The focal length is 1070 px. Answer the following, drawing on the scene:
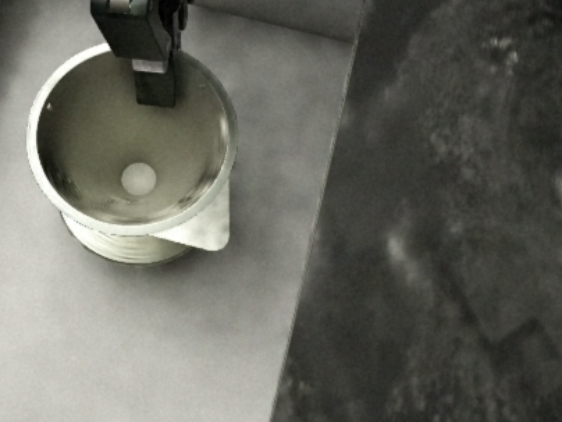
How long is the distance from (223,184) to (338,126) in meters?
0.072

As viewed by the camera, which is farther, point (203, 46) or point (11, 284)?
point (203, 46)

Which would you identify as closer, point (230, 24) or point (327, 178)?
point (327, 178)

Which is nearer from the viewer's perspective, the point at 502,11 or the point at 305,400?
the point at 305,400

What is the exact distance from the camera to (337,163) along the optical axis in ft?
1.681

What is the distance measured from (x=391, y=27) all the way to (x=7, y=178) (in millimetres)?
275

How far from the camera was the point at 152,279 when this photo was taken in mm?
660

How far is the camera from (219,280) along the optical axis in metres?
0.663

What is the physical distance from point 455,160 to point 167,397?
234mm

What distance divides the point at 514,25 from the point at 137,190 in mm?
231

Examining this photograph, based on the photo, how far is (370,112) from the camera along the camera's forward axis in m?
0.524

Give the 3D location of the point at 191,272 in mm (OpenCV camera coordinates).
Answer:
(-56, 38, 664)

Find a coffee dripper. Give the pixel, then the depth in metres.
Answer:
(99, 148), 0.602 metres

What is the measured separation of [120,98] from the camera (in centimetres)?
59.2

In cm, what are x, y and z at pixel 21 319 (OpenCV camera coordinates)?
(-15.7, 6.6, 64.4)

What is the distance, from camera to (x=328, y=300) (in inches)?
19.20

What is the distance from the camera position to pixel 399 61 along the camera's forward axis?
1.756 feet

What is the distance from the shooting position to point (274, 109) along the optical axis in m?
0.709
